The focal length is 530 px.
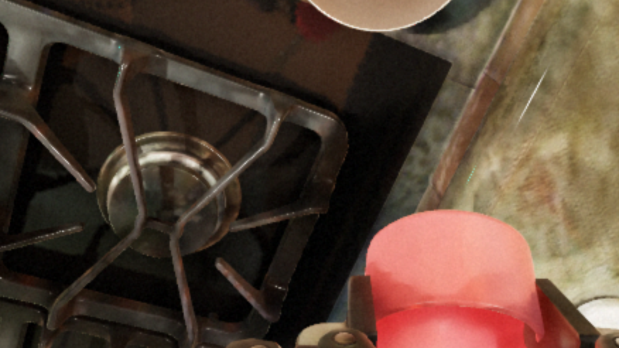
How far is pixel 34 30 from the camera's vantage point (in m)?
0.349

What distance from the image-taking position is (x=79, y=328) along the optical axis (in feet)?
1.484

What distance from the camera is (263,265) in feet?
1.541

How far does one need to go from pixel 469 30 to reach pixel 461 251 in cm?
29.1

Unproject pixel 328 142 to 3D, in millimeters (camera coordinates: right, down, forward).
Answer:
(15, -24, 396)

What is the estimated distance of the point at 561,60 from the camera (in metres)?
0.233

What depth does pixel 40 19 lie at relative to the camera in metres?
0.346

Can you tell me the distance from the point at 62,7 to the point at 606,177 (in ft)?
1.167

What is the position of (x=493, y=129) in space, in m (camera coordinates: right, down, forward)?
(0.091, -0.022, 0.256)

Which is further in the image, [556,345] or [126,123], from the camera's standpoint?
[126,123]

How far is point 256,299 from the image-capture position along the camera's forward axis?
420 millimetres

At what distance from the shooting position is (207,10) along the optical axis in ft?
1.230

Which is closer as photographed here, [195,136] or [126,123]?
[126,123]

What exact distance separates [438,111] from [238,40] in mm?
166

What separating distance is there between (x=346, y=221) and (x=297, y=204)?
77 millimetres

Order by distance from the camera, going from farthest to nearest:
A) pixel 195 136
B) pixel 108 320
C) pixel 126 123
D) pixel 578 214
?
pixel 108 320
pixel 195 136
pixel 126 123
pixel 578 214

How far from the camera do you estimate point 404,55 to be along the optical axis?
39.7 cm
